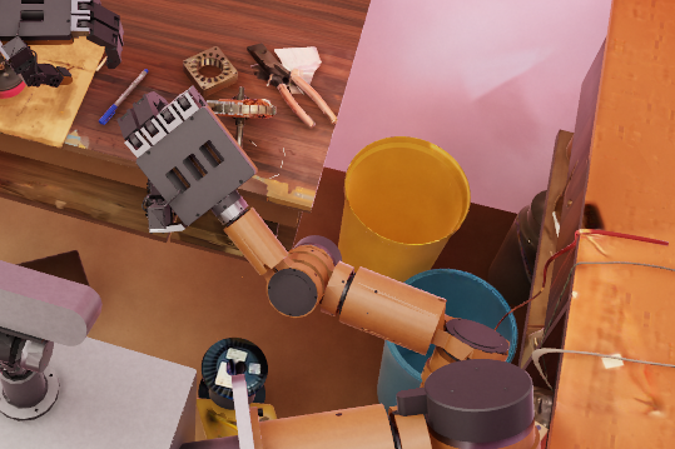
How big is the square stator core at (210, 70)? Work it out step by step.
Physical size ≈ 8.1 cm
Opposite edges: (190, 81), (230, 61)
Size in pixels = √((230 − 190)² + (81 − 61)²) = 45 px
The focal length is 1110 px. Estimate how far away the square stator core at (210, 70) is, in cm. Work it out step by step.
Distance = focal length × physical size / size in pixels = 1110 × 8.1 / 45 = 199.8 cm
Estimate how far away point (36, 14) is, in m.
1.693
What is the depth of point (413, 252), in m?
2.336
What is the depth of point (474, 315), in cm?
248.6
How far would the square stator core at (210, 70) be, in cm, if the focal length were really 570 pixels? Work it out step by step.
Distance = focal length × physical size / size in pixels = 570 × 8.1 / 45 = 102.6 cm
